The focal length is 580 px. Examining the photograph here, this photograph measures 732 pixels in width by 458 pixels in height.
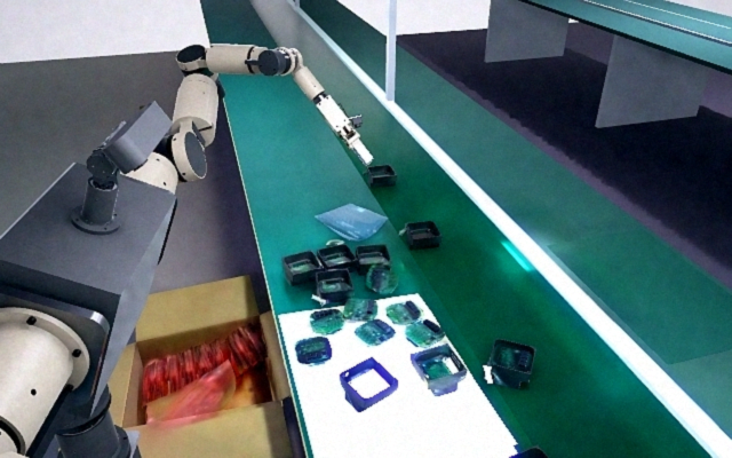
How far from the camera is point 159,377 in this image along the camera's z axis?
1.807 m

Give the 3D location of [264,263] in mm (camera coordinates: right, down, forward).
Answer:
(-287, 99, 1631)

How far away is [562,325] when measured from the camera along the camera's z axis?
4.602 ft

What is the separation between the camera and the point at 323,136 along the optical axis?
243.2 cm

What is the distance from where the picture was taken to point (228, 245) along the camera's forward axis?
3.148 metres

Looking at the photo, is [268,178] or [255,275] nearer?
[268,178]

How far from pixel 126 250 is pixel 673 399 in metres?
1.087

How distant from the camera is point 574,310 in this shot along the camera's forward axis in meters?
1.451

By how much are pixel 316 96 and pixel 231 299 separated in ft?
3.087

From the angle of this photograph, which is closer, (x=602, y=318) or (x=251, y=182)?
(x=602, y=318)

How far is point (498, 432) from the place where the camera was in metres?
1.130

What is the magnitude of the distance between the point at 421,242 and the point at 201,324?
0.832 metres

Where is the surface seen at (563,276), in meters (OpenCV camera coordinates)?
(0.530, 0.128, 1.548)

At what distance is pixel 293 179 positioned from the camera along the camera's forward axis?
2090mm

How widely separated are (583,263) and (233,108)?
1.798 metres

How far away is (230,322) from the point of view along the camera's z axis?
197.7 cm

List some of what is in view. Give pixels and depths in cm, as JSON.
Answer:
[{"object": "black housing", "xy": [294, 276], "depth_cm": 150.2}, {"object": "green circuit board", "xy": [308, 349], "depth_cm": 131.2}, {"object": "translucent blue bag", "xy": [352, 229], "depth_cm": 171.1}]

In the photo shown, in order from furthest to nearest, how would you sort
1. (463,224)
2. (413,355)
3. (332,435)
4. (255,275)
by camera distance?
(255,275) → (463,224) → (413,355) → (332,435)
